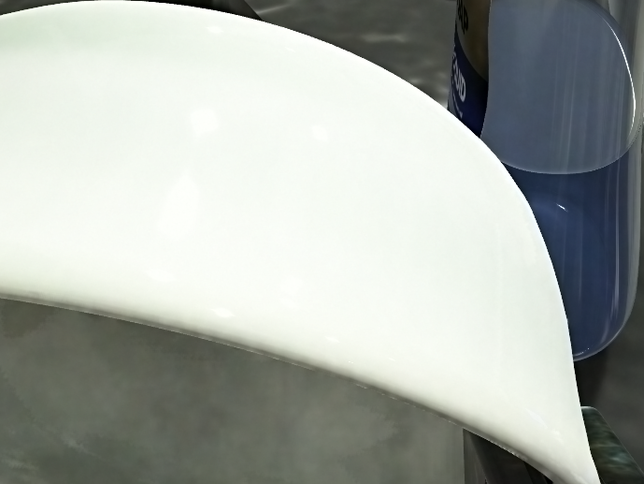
What's the camera depth reading for pixel (608, 383) in cm? Answer in JSON.
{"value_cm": 30.3}
Is pixel (296, 434) nearer the camera than pixel (61, 141) is? Answer in JSON.
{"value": false}
What is the distance between the camera and pixel (273, 38) in cm? Answer in JSON.
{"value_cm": 12.6}
distance camera pixel (77, 320)
Report lengths in cm. Answer in JSON.
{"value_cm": 20.2}
Let me know how far beyond pixel (455, 154) pixel (179, 427) sits along the viewing direction. Report lengths in cm. Answer in JSON.
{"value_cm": 7.6}
